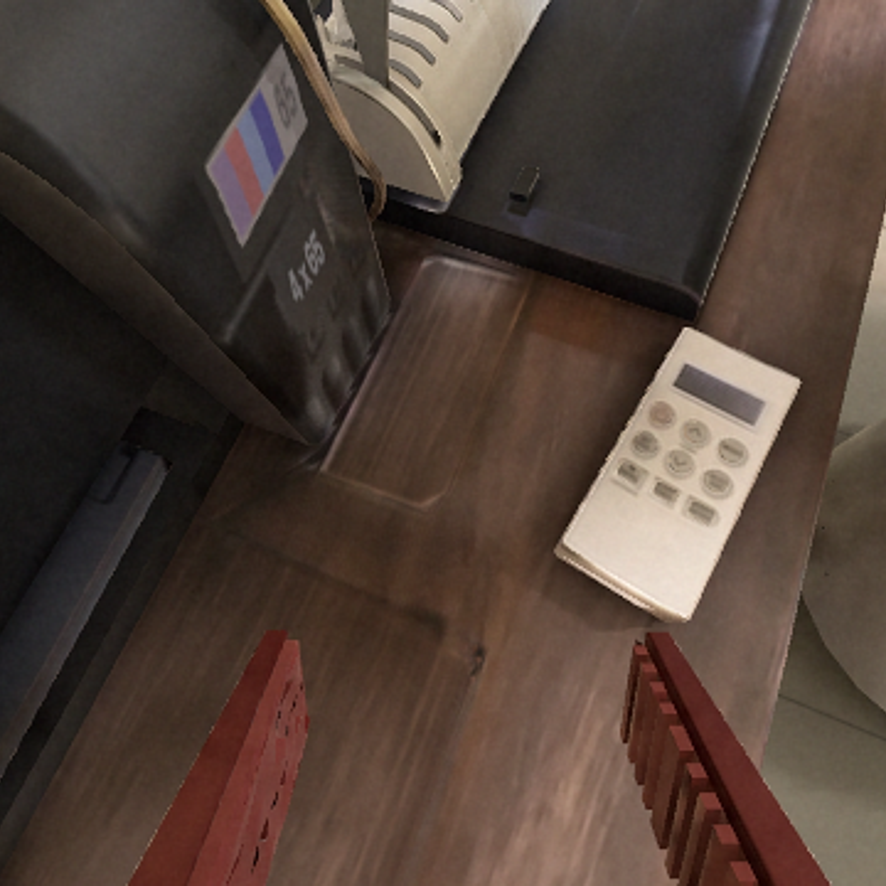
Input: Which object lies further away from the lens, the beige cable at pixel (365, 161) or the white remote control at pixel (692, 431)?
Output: the white remote control
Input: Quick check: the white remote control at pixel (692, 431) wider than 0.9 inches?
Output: yes
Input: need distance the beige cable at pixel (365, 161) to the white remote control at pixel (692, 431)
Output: about 15 centimetres
